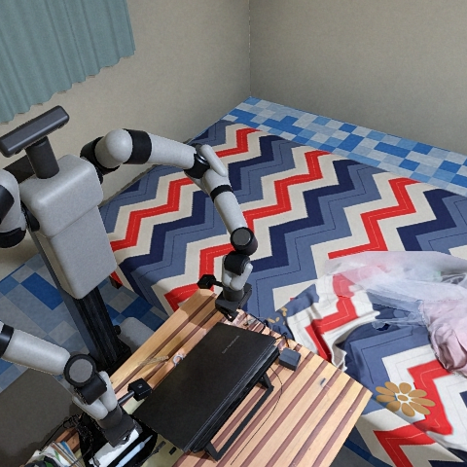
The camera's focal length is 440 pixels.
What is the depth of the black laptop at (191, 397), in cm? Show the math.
Physical span ≈ 34.5 cm
Edges: (158, 433), (253, 331)
Apparent span = √((253 − 158)² + (433 − 331)²) = 139 px
Distance = focal length × physical span / apparent span = 440 × 34.5 / 139 = 109.2 cm
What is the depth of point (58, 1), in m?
2.116
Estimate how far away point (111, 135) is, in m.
1.069
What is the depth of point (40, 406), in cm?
138.2
